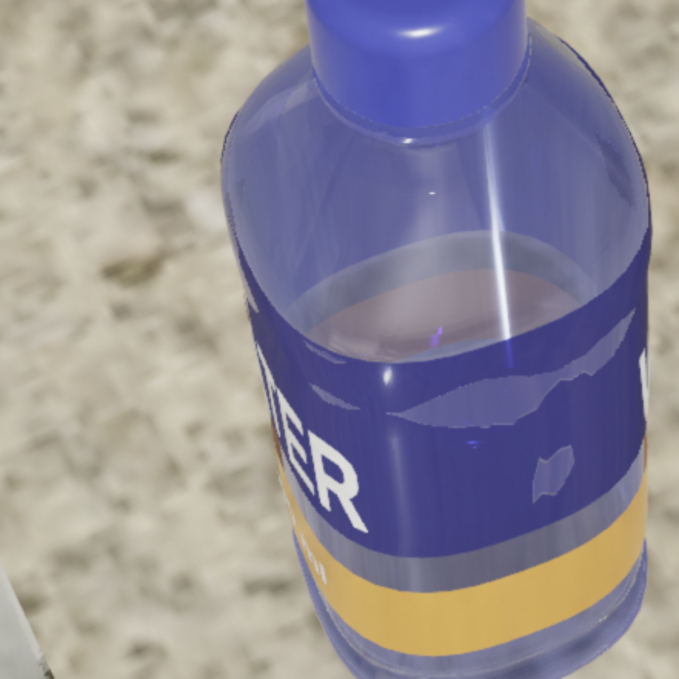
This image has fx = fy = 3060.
Tell me which of the blue capped water bottle located at column 428, row 325 and pixel column 100, row 93 sits nearer to the lens. Tell me briefly. Answer: I'd say the blue capped water bottle located at column 428, row 325.
How far off is pixel column 116, row 399 from whoever took this picture in centimetres? No need to be exact. Tell me briefly. Answer: About 60 cm from the camera.
What is the distance between the camera and pixel column 350, row 464 in centimetres? No need to be exact. Tell me briefly. Answer: Close to 48 cm.
distance from camera to pixel column 5, row 370 in centimetres? No need to be exact. Tell me briefly. Answer: That's 60 cm.
Given pixel column 8, row 635 and pixel column 134, row 334, return the one farther from the camera. Tell me briefly. Answer: Pixel column 8, row 635 is the more distant one.
Distance of pixel column 76, row 282 from the lens in centimetres? No need to be exact. Tell me briefly. Answer: Maybe 61 cm.
Next, the distance between pixel column 5, row 370 and the blue capped water bottle located at column 428, row 325. [centimetres] No need to be exact. Tell me briefly. Answer: That's roughly 18 cm.
